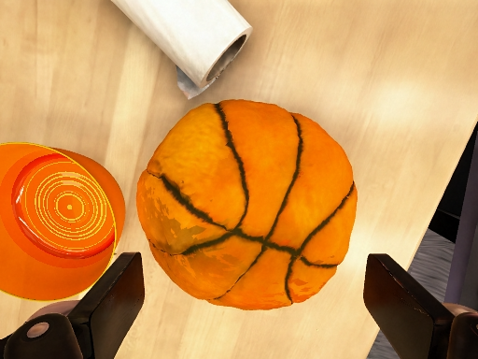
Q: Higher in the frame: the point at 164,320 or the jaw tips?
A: the jaw tips
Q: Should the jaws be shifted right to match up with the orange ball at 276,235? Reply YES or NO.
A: YES
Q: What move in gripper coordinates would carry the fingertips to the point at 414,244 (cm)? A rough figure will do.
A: 15 centimeters to the right, 5 centimeters down and 12 centimeters forward
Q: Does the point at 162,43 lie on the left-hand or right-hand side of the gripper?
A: left
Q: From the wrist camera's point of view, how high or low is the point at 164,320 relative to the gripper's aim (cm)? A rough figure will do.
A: 13 centimeters down
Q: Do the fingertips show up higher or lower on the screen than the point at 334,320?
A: higher
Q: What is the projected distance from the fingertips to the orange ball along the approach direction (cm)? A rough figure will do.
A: 2 centimeters
